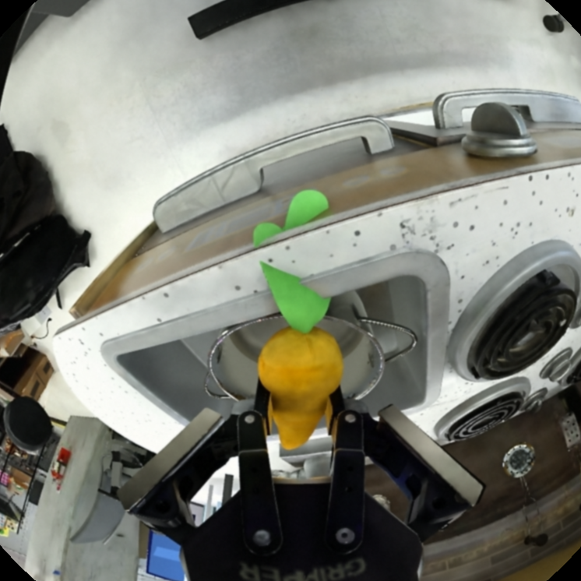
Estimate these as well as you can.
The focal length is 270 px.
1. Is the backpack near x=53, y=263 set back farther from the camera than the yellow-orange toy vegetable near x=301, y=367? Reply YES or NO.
YES
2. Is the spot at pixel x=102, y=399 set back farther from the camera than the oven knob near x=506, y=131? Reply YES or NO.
YES
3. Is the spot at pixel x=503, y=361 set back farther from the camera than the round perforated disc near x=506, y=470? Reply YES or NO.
NO
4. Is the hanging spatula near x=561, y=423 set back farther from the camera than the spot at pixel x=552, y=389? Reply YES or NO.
NO
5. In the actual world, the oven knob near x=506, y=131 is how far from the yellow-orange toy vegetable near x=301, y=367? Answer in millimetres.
about 189 millimetres
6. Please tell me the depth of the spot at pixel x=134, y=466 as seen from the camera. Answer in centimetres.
about 108.1 centimetres
